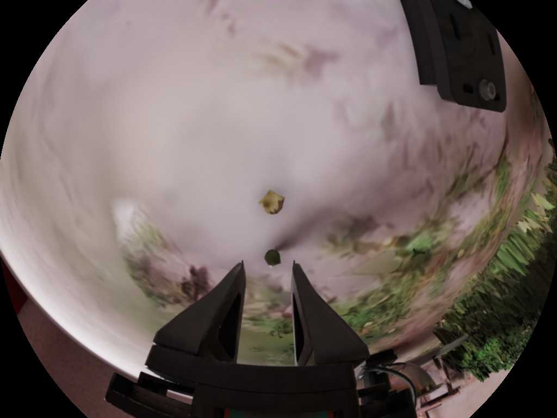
pixel <100, 102> distance from viewpoint: 0.078 metres
pixel <192, 288> camera depth: 0.161 metres
depth of pixel <336, 43>: 0.071 metres
pixel <382, 152>–pixel <336, 43> distance: 0.067 metres
pixel <382, 152> observed depth: 0.101 metres
pixel <358, 305> distance from viewpoint: 0.177 metres
